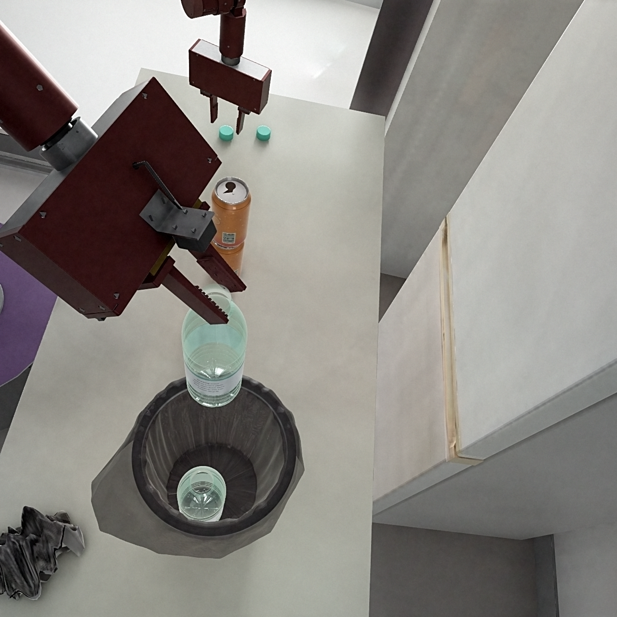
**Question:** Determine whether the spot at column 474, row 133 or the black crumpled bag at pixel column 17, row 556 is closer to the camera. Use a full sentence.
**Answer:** Of the spot at column 474, row 133 and the black crumpled bag at pixel column 17, row 556, the one in front from the camera's view is the black crumpled bag at pixel column 17, row 556.

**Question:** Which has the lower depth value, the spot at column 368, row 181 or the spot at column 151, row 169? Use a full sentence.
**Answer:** Of the spot at column 151, row 169 and the spot at column 368, row 181, the one nearer the lens is the spot at column 151, row 169.

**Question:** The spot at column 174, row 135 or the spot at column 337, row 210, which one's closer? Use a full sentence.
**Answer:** Of the spot at column 337, row 210 and the spot at column 174, row 135, the one in front from the camera's view is the spot at column 174, row 135.

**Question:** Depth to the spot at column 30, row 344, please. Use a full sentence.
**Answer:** In camera coordinates, the spot at column 30, row 344 has a depth of 141.0 cm.

